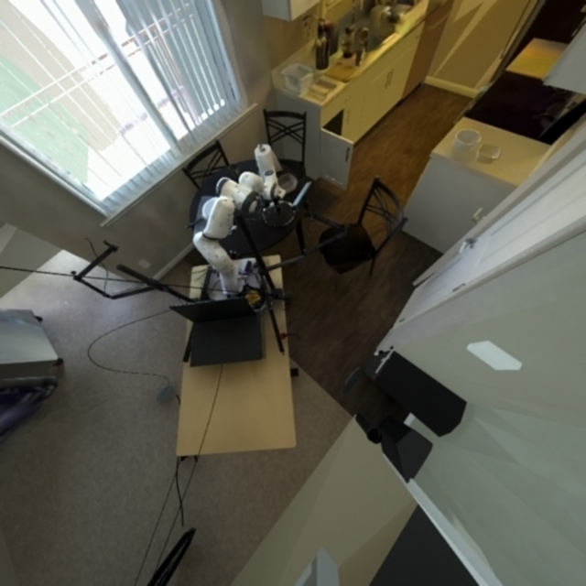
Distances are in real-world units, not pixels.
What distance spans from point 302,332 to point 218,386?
1062 millimetres

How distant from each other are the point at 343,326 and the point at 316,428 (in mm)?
955

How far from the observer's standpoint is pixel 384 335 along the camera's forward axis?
203.4 centimetres

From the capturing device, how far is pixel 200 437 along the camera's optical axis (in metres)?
1.186

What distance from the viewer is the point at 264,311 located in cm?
140.2

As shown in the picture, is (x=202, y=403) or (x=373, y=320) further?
(x=373, y=320)

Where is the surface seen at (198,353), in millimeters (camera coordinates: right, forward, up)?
(-557, 1217, -358)

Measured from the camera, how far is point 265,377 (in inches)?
49.49

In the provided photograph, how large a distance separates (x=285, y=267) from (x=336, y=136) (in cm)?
143.2

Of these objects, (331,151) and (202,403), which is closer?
(202,403)

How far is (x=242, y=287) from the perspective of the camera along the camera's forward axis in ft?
4.703

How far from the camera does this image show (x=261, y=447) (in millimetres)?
1135

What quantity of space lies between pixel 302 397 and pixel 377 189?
1914mm

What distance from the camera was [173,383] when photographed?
209.3 centimetres

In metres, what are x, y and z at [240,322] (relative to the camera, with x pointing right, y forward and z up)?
(-0.319, 1.254, -0.180)

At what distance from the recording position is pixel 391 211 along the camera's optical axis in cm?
251.8

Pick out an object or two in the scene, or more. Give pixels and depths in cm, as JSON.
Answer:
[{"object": "chair", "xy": [294, 164], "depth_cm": 234.4}]

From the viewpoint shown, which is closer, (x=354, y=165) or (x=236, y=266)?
(x=236, y=266)
